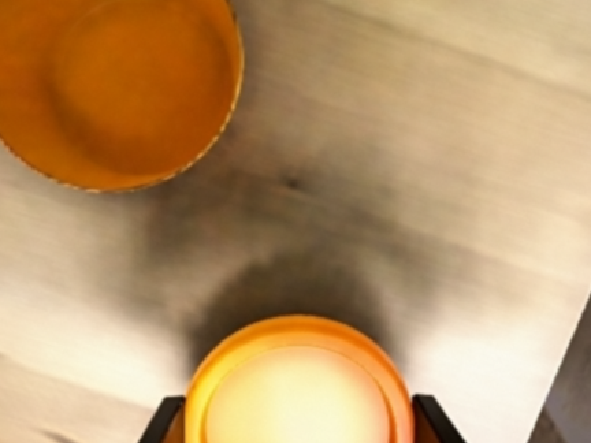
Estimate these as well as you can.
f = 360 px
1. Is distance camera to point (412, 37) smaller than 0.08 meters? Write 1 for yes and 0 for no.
0
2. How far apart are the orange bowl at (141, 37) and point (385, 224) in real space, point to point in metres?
~0.111 meters
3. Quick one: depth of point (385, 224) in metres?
~0.138 meters
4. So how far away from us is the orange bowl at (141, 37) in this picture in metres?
~0.126 meters
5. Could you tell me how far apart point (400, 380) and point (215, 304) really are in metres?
~0.070 meters
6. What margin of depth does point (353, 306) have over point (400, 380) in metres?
~0.022 meters
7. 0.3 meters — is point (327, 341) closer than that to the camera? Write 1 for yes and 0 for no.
1
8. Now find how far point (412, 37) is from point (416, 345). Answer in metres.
~0.115 meters
